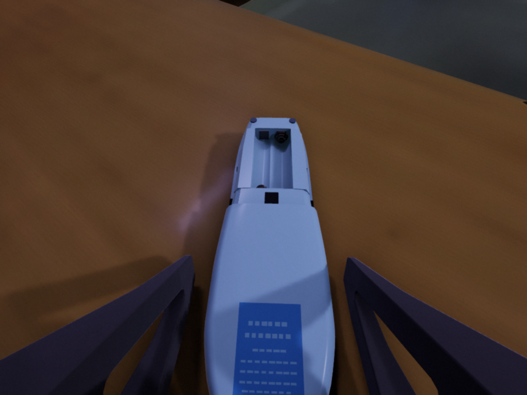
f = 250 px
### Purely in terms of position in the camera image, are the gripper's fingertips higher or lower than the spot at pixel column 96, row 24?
Lower

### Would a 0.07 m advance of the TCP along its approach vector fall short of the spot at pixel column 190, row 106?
Yes

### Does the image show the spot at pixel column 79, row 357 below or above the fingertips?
Below

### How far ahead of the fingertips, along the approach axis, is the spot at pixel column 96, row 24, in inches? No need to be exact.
About 10 in

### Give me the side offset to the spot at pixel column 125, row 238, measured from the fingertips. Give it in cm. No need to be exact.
Left: 8 cm

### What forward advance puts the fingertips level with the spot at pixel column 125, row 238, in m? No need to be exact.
About 0.02 m

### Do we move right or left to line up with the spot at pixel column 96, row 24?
Left

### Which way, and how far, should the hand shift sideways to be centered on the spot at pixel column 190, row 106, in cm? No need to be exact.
Left: 6 cm

